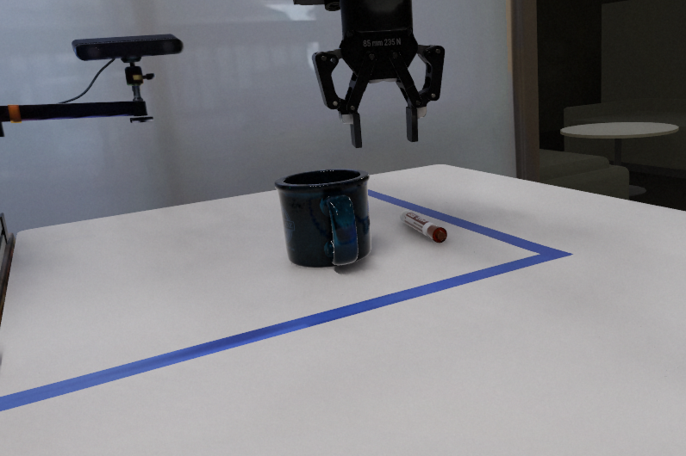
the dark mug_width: 94 millimetres
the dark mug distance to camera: 645 millimetres
